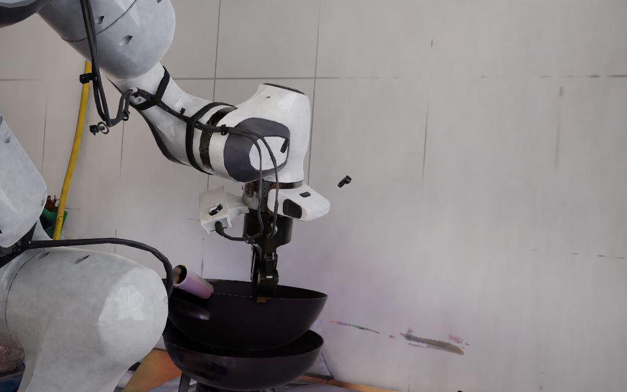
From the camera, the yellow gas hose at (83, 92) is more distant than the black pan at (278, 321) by 509 mm.
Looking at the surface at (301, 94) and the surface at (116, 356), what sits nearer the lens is the surface at (116, 356).
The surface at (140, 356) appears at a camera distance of 545 mm.
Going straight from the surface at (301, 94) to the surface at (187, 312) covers 398 mm.
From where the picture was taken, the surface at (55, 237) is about 1416 mm away.
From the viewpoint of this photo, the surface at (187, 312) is 927 mm away.
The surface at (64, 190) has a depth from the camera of 1419 mm.
